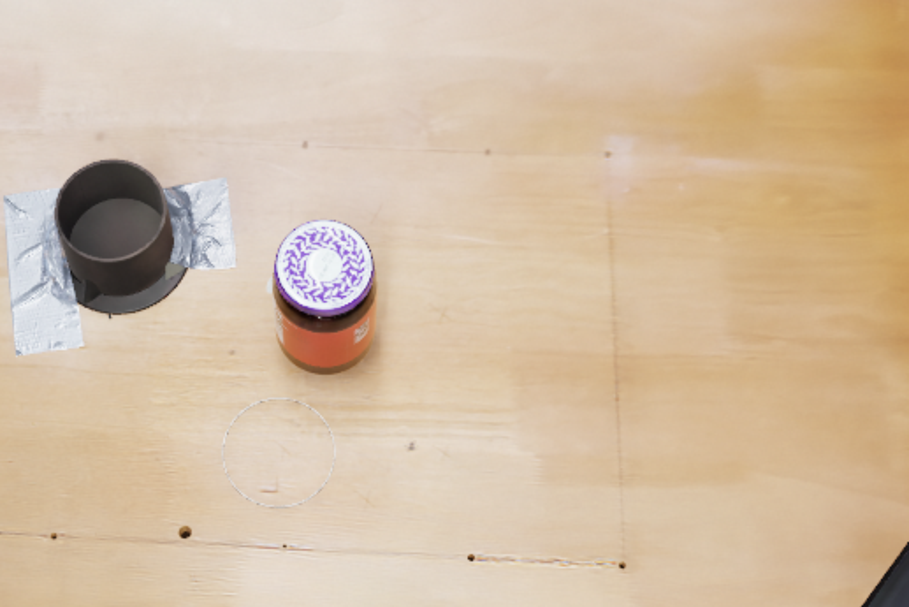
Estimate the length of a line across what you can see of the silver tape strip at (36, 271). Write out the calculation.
Actual span: about 4.5 cm
Edges: (8, 274), (68, 268)
Span in pixels = sqrt((68 - 8)^2 + (274 - 268)^2) = 60 px
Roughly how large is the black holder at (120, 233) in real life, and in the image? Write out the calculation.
Actual span: about 11.4 cm
Edges: (94, 162), (140, 311)
Span in pixels = sqrt((140 - 94)^2 + (311 - 162)^2) = 156 px
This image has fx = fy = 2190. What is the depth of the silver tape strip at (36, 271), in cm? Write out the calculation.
Depth = focal length * actual span / span in pixels = 2190 * 4.5 / 60 = 164.2 cm
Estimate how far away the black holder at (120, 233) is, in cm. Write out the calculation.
Depth = focal length * actual span / span in pixels = 2190 * 11.4 / 156 = 160.0 cm
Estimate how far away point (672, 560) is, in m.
1.487
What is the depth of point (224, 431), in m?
1.540
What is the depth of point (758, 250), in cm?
157.6
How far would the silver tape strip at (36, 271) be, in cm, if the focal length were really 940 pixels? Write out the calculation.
Depth = focal length * actual span / span in pixels = 940 * 4.5 / 60 = 70.5 cm
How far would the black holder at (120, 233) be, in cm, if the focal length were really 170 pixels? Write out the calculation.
Depth = focal length * actual span / span in pixels = 170 * 11.4 / 156 = 12.4 cm
